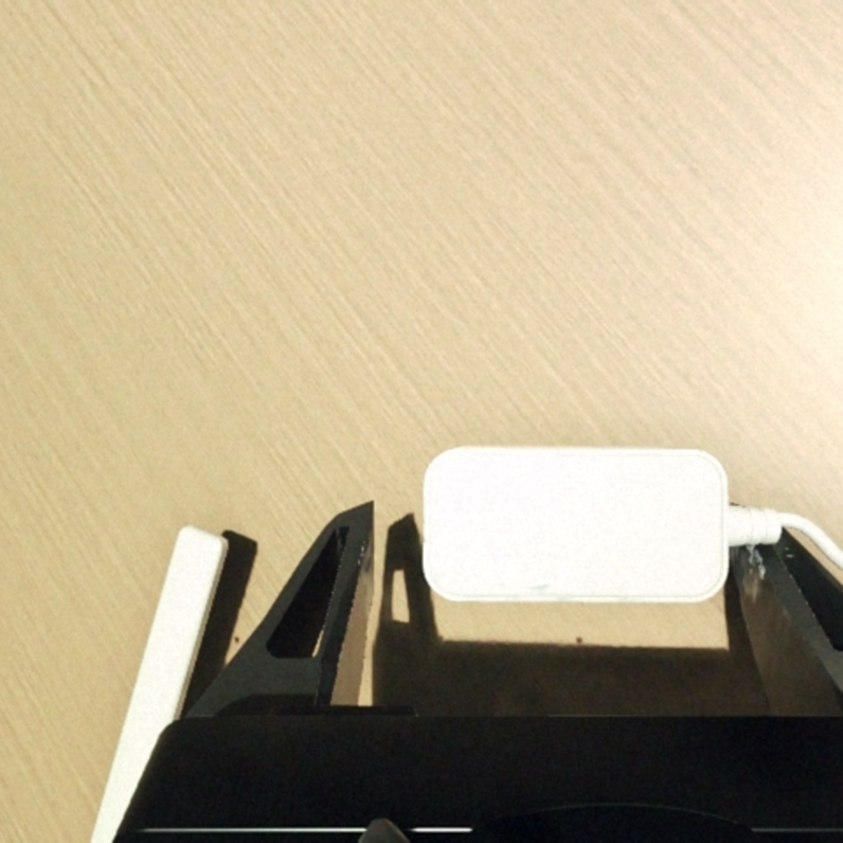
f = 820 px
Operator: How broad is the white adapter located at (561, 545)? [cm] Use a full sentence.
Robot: The real width of the white adapter located at (561, 545) is roughly 2.8 centimeters.
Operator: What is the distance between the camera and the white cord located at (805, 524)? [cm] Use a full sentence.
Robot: The white cord located at (805, 524) sits 15.5 centimeters from the camera.
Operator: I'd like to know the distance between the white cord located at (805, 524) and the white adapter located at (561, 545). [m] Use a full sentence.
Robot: The Euclidean distance from the white cord located at (805, 524) to the white adapter located at (561, 545) measures 0.047 meters.
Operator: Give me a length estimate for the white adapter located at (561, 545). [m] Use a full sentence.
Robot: In the real world, the longest dimension of the white adapter located at (561, 545) is about 0.067 meters.
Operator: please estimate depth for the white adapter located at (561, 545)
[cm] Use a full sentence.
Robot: The camera sees the white adapter located at (561, 545) at a depth of 15.0 centimeters.
